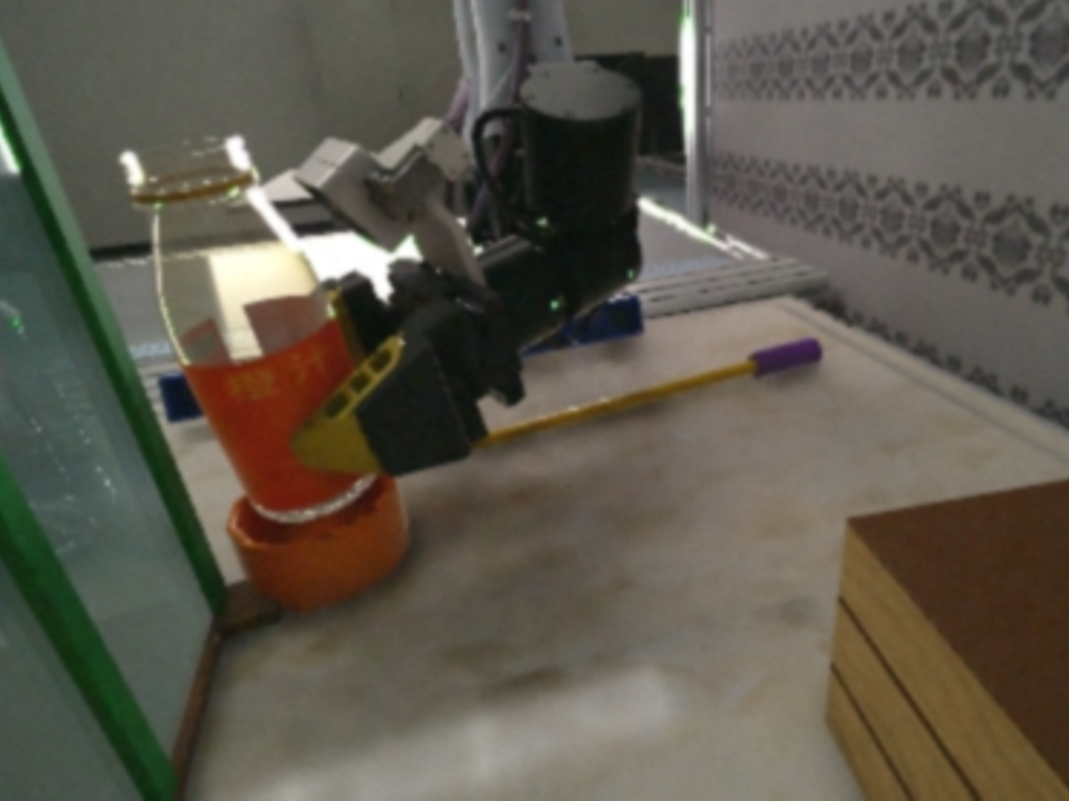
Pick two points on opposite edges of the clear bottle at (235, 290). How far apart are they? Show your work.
Real size ≈ 15.7 cm
Opposite edges: (167, 143), (336, 510)
Size in the image = √((336 − 167)² + (510 − 143)²) = 404 px
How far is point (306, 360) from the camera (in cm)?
23.2
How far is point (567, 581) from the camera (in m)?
0.264
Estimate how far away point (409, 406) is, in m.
0.239
